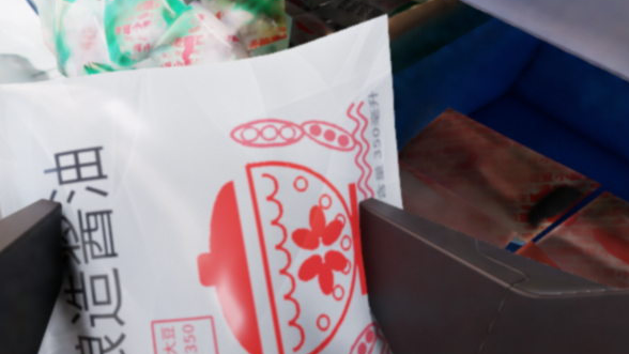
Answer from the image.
- how about the spot at pixel column 372, row 104, is it farther than 27 cm from the camera
= no
- Estimate the camera's range to the spot at pixel column 494, row 329. In centimetres, please.
= 7.5
- What's the distance to the spot at pixel column 612, row 180 from the camera position in centimetres?
= 48.7
- How far back from the lens is the spot at pixel column 81, row 144 in centimetres?
= 8.4
- Give me the depth of the spot at pixel column 158, row 272. In centimetres, please.
= 8.0
- Can you tell how far the spot at pixel column 442, row 259 is from the camera in centimetres?
= 8.4
- How far are the spot at pixel column 612, row 180 and the spot at pixel column 442, row 259 from each other in centimetres?
= 46.4
- Can you tell how far the spot at pixel column 625, row 21 is from the camera in centimetres?
= 11.8
